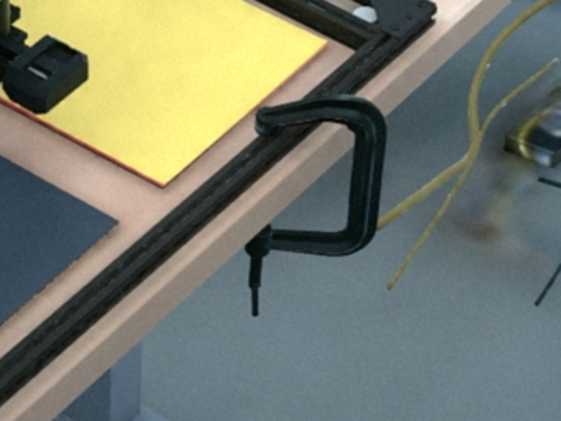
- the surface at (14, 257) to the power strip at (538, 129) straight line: 146 cm
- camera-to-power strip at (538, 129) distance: 314 cm
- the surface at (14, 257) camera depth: 179 cm
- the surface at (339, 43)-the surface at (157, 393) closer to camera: the surface at (339, 43)
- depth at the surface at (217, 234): 183 cm
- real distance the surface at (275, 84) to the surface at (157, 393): 90 cm
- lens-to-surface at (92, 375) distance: 175 cm
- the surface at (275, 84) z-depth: 196 cm
